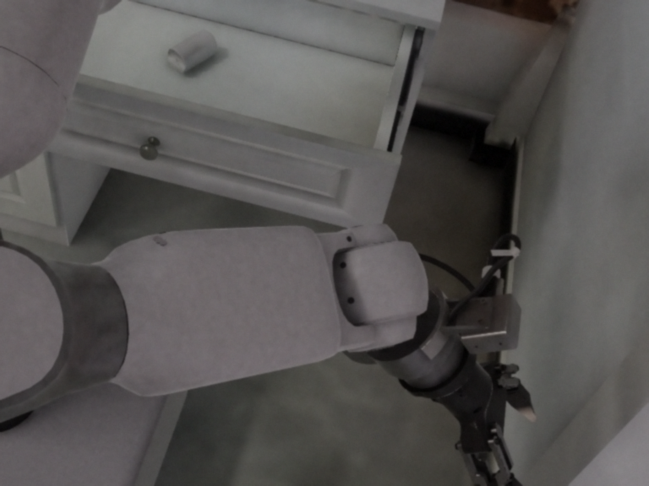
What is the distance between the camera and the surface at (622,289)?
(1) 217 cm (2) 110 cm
(2)
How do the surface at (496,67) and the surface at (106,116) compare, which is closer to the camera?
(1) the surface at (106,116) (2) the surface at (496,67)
(1)
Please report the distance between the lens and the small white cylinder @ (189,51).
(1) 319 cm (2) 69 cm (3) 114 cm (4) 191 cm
(3)
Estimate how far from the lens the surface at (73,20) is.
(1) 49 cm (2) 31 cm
(1)
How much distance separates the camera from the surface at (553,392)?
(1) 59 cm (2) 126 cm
(2)
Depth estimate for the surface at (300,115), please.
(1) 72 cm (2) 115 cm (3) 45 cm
(2)
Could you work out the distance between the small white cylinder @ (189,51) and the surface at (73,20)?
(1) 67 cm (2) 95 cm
(1)
